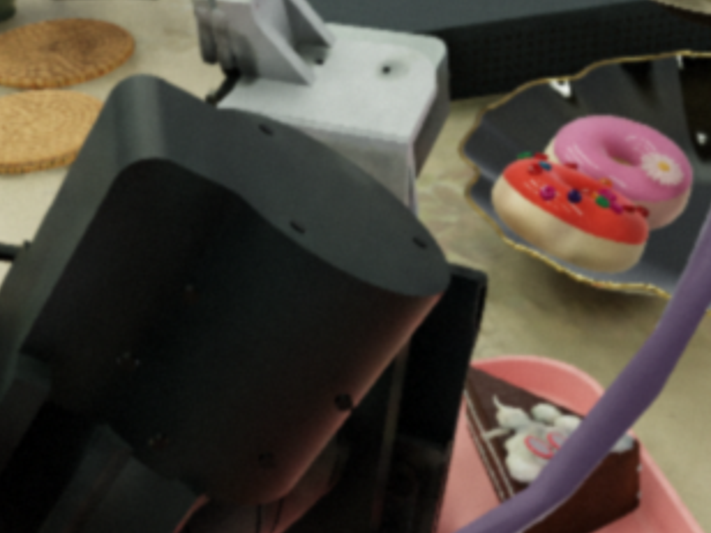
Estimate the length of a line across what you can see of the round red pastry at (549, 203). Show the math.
True size ≈ 6.7 cm
Endpoints: (498, 179), (643, 247)
Apparent size = √((643 − 498)² + (247 − 179)²) = 160 px
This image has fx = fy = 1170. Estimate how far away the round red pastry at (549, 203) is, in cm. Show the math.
Depth = focal length × true size / apparent size = 1170 × 6.7 / 160 = 49.0 cm
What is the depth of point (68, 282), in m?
0.209
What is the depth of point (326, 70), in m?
0.302
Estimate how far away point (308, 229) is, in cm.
20.6
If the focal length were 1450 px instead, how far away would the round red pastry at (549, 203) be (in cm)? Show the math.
Depth = focal length × true size / apparent size = 1450 × 6.7 / 160 = 60.7 cm
